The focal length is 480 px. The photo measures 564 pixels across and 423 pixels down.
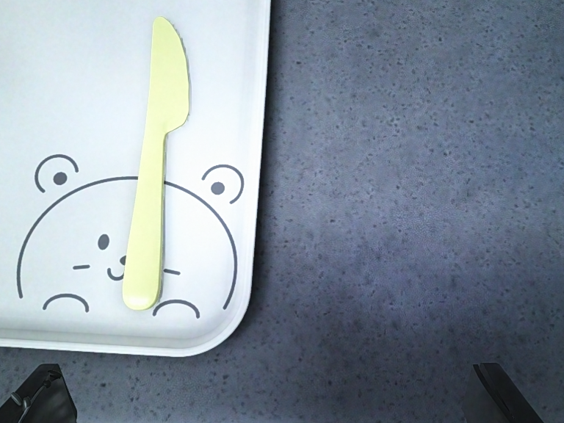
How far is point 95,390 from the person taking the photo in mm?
241

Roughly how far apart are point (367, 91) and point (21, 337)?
22.1cm

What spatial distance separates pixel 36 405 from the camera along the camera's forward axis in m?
0.106

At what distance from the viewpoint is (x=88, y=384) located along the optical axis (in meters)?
0.242

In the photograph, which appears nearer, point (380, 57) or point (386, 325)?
point (386, 325)

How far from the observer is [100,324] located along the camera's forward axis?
24.5 cm

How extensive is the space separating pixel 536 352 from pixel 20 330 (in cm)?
25.7

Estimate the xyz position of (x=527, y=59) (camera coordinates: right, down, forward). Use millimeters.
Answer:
(142, -88, 274)

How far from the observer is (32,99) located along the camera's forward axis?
0.276 metres

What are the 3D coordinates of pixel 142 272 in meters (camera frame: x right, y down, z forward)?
(-0.070, 0.031, 0.244)

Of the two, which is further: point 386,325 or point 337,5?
point 337,5

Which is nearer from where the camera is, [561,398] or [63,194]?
[561,398]

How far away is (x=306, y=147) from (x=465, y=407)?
0.561 feet

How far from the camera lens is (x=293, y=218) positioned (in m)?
0.258

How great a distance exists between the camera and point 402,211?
0.841 feet

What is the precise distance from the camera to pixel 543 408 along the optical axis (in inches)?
9.08

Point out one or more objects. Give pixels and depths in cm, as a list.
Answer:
- light yellow knife (139,264): 24.5 cm

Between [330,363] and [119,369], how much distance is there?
4.16 inches
